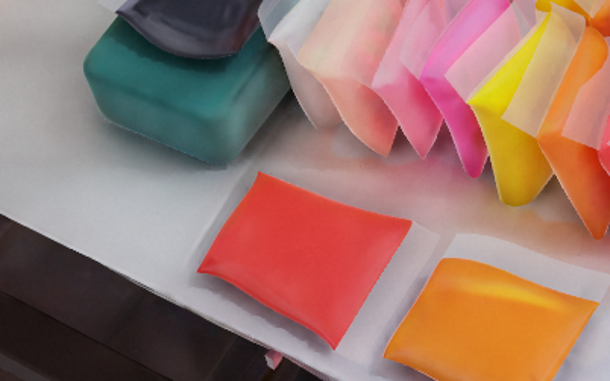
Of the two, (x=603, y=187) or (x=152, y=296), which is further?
(x=152, y=296)

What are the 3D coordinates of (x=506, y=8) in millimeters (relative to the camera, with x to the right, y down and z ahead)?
(74, -68, 543)

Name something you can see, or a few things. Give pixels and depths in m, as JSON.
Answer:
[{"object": "red bag", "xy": [358, 263], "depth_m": 0.530}, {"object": "orange bag", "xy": [501, 319], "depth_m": 0.507}]

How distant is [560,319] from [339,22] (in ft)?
0.446

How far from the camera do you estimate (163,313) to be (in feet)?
4.734

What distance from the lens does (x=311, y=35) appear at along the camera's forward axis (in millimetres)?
539

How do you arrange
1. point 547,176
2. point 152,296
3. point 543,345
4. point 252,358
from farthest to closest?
point 152,296
point 252,358
point 547,176
point 543,345

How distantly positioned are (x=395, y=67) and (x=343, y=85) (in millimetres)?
21

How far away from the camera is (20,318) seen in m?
0.795

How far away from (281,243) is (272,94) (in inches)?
2.81

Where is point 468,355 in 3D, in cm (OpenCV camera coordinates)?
(5.5, 5.6, 50.0)

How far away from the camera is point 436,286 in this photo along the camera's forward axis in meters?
0.517

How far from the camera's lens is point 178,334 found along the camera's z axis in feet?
4.683

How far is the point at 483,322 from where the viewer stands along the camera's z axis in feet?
1.661

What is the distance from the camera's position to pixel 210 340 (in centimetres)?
141.9

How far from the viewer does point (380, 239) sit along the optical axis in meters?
0.535

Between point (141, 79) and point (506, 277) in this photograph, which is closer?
point (506, 277)

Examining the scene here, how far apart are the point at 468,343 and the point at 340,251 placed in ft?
0.199
